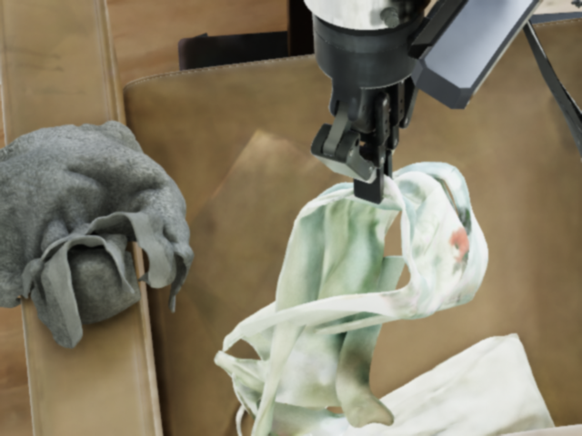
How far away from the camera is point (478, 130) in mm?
2033

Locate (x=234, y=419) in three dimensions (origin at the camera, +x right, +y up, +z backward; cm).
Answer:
(-5.7, -20.1, -194.4)

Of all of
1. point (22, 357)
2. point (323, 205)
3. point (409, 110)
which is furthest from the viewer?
point (22, 357)

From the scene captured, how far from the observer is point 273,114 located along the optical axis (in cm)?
204.8

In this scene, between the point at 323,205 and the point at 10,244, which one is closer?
the point at 323,205

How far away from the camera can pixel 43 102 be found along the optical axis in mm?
1812

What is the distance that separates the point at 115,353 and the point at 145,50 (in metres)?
0.991

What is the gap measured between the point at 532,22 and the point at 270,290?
72.9 cm

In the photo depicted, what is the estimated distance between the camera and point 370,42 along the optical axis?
1.266 meters

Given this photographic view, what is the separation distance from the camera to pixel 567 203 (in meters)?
2.009

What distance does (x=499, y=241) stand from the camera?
6.533 ft

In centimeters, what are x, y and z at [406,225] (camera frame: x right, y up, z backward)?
(8.3, -0.6, -139.3)

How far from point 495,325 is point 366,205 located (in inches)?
18.83

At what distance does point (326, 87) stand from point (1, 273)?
0.482 m

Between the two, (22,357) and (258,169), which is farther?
(22,357)

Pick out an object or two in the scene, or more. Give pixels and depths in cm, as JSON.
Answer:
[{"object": "dark gray cloth", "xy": [56, 195], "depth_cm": 166.9}]

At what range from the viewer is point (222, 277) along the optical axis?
1.988 meters

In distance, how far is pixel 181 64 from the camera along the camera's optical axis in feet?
8.242
